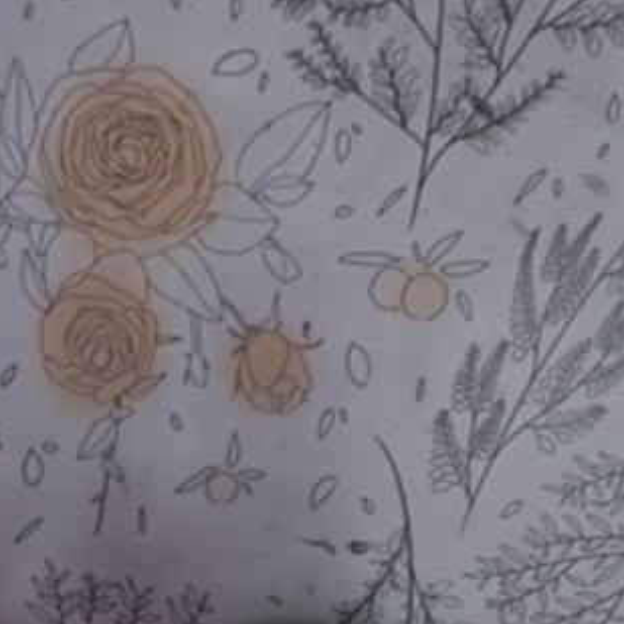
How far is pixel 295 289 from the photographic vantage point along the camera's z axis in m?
0.137

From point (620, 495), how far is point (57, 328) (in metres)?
0.137

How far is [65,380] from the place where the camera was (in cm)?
13.6

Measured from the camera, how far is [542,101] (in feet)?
0.446

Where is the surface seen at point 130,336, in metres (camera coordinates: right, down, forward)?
(-0.041, 0.006, 0.136)

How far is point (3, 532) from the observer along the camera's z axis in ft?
0.452

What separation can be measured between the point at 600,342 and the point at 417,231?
0.049 metres

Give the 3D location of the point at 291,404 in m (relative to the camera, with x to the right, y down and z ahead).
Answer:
(-0.005, 0.022, 0.138)

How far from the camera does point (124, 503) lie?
5.44 inches

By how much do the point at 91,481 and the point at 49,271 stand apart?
0.049m

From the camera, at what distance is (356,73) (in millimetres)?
135

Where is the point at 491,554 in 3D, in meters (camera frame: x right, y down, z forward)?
(0.043, 0.058, 0.141)

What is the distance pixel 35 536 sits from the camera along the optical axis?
13.8 centimetres

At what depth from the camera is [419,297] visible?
137 millimetres

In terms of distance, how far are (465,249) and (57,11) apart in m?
0.102

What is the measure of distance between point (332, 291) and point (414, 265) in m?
0.020

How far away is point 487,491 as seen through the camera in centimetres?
14.0
